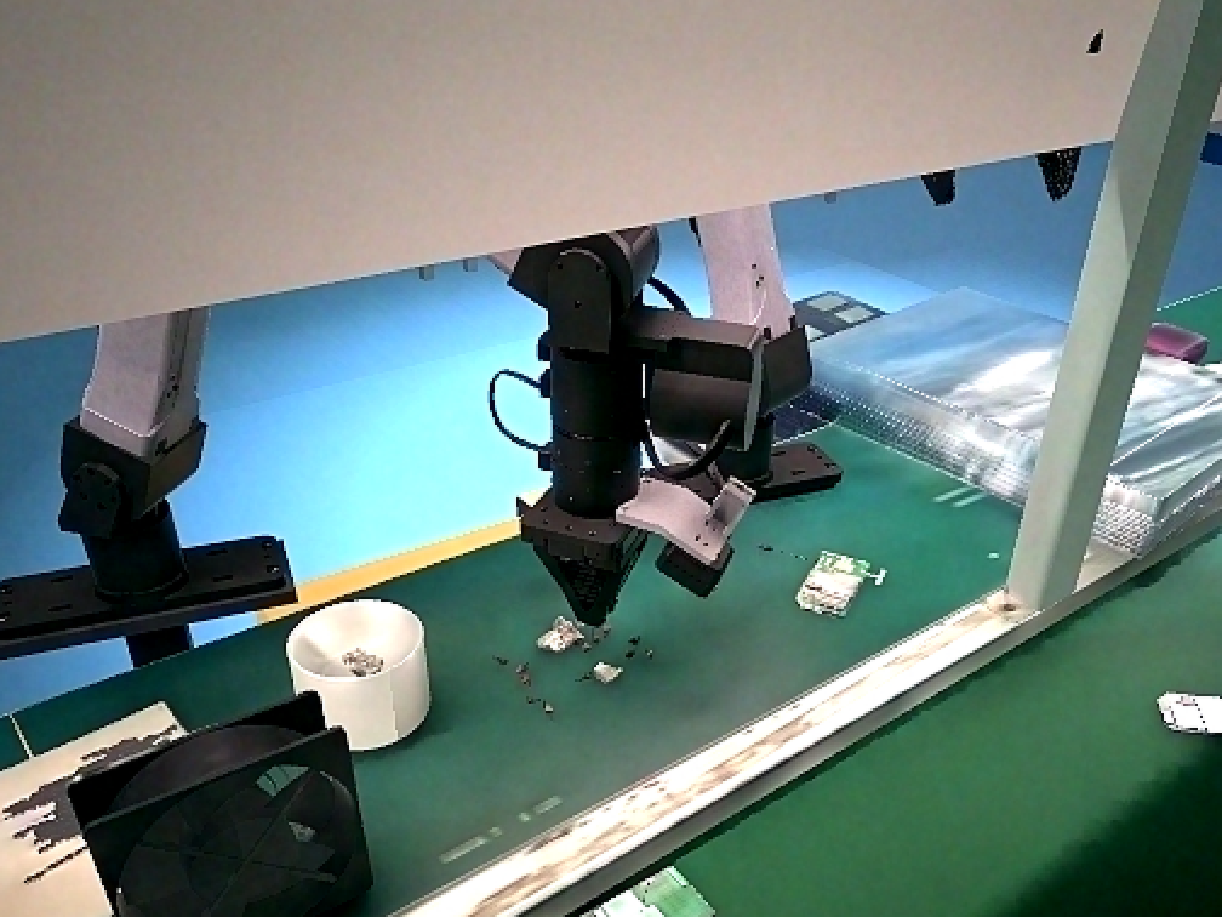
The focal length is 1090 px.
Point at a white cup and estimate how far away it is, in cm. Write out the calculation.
Position in the image: (377, 629)
Edges: (351, 601), (365, 749)
Apparent size = √((365 - 351)² + (749 - 601)²) = 149 px
Actual size ≈ 10.4 cm
Depth = focal length · actual size / apparent size = 1090 · 10.4 / 149 = 76.1 cm
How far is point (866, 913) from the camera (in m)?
0.66
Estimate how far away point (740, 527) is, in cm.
97.9
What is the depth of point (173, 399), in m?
0.72
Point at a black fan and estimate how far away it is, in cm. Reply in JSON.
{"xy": [178, 838], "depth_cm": 55.3}
